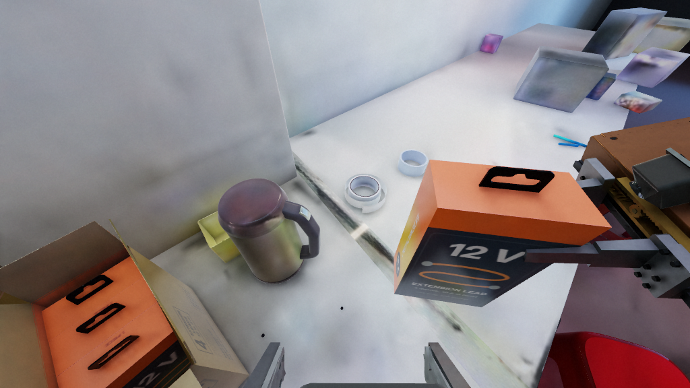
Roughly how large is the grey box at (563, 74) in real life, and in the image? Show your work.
Actual span ≈ 27.8 cm
Opposite edges: (555, 109), (569, 49)
Span in pixels = √((569 − 555)² + (109 − 49)²) = 62 px
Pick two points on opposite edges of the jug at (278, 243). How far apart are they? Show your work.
Actual span ≈ 16.4 cm
Opposite edges: (247, 264), (315, 220)
Span in pixels = √((315 − 247)² + (264 − 220)²) = 81 px
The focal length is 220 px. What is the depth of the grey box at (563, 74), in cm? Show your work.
Depth = focal length × actual span / span in pixels = 220 × 27.8 / 62 = 98.6 cm
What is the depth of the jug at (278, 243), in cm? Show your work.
Depth = focal length × actual span / span in pixels = 220 × 16.4 / 81 = 44.5 cm
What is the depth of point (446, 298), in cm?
27.0
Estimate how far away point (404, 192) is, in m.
0.688
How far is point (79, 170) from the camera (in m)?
0.366
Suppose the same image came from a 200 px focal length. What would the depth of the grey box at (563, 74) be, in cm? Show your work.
Depth = focal length × actual span / span in pixels = 200 × 27.8 / 62 = 89.7 cm
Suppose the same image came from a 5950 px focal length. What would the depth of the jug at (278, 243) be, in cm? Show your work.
Depth = focal length × actual span / span in pixels = 5950 × 16.4 / 81 = 1204.7 cm
